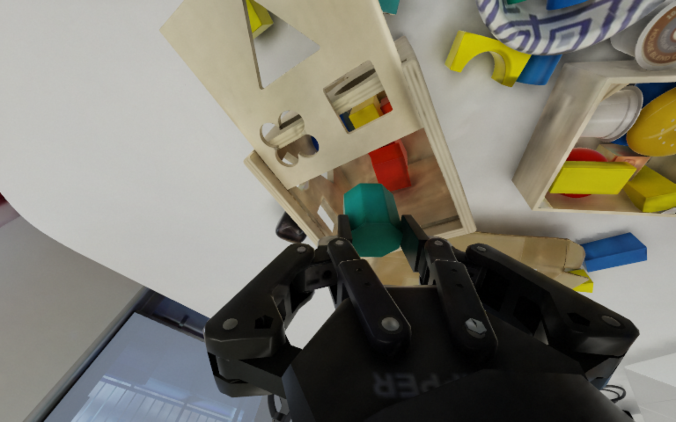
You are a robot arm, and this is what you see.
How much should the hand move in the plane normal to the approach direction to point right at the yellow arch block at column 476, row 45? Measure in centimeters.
9.8 centimeters right, 12.6 centimeters up.
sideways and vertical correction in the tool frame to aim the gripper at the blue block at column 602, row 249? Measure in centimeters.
34.5 centimeters right, 10.4 centimeters down.
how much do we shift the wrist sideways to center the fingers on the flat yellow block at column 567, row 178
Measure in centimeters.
20.1 centimeters right.
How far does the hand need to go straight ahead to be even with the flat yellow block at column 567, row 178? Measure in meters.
0.075 meters.
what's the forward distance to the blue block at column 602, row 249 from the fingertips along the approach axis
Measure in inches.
5.2 inches.
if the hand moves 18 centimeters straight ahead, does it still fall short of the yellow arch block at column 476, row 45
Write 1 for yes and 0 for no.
0
